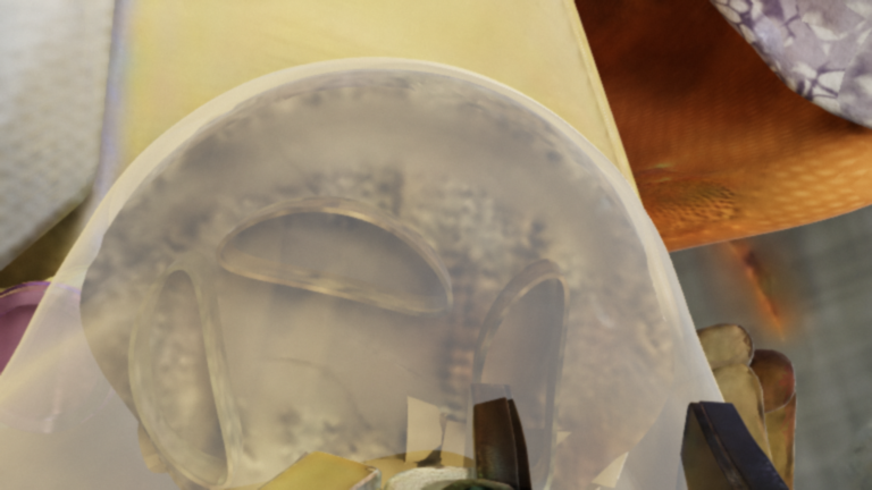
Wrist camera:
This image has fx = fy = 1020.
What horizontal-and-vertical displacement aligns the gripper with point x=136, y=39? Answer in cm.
13.1 left, 5.6 up

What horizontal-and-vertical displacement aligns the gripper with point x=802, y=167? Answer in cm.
11.2 right, 0.6 up

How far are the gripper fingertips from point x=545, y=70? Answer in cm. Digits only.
21.0

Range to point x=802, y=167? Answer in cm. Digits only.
38.9

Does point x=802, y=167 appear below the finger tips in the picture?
no

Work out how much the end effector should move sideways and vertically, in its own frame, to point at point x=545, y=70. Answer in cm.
1.1 right, 4.5 up

